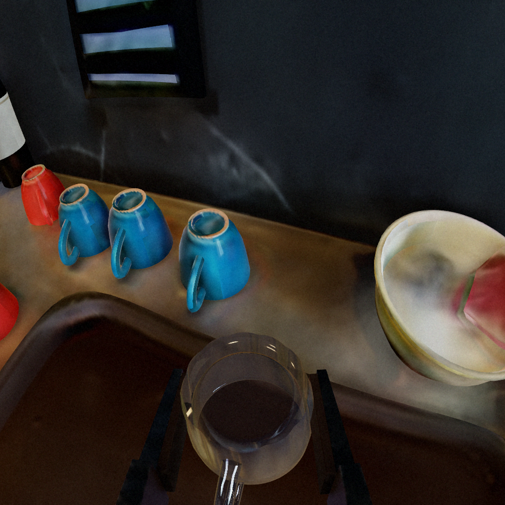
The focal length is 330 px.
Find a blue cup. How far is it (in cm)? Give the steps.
Pixel: (204, 242)
Opposite edges: (199, 210), (221, 299)
Span in the image = sqrt((221 - 199)^2 + (299 - 210)^2) = 92 px
Actual span: about 7.5 cm
Depth = focal length * actual span / span in the image = 330 * 7.5 / 92 = 26.9 cm
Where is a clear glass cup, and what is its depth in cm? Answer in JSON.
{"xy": [246, 387], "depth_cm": 9.4}
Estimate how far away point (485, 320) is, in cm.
20.2
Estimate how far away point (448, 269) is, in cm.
25.8
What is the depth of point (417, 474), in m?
0.169
